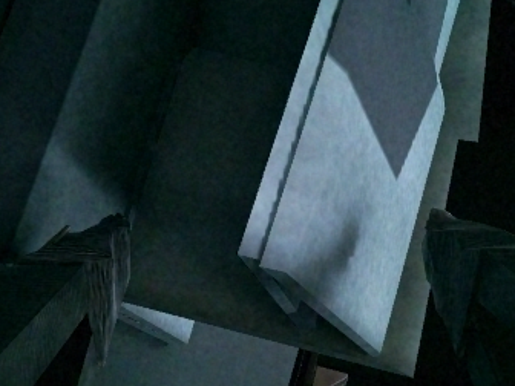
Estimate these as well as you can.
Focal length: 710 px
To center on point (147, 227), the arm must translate left.
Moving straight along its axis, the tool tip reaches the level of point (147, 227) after 0.035 m.
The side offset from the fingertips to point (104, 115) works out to 0.039 m left.
